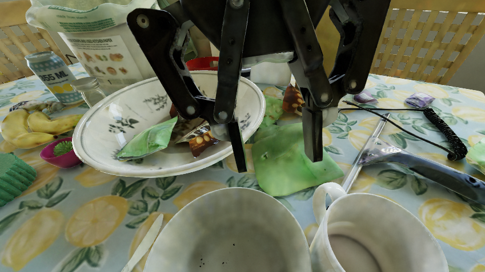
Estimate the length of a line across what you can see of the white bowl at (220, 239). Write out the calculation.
Actual span ≈ 14.8 cm
Opposite edges: (146, 259), (311, 259)
Span in pixels = 311 - 146 = 165 px
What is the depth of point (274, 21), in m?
0.10
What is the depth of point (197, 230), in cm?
21.5
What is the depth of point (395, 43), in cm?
83.6
